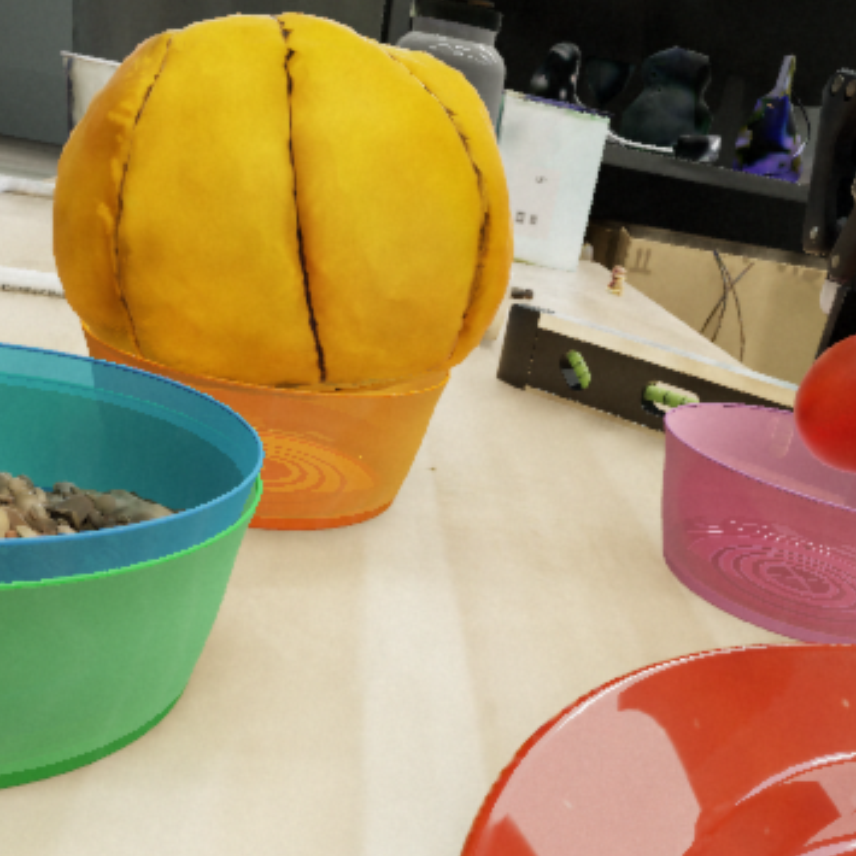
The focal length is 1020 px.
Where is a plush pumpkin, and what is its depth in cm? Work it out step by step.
Location: (167, 213)
Edges: (57, 168), (513, 233)
Size in the image = √((513 - 57)² + (233 - 168)²) = 461 px
True size ≈ 12.5 cm
Distance = focal length · true size / size in the image = 1020 · 12.5 / 461 = 27.7 cm
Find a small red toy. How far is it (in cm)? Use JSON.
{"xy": [845, 440], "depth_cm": 31.4}
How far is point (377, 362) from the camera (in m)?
0.290
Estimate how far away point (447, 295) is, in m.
0.283
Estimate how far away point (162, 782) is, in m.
0.197
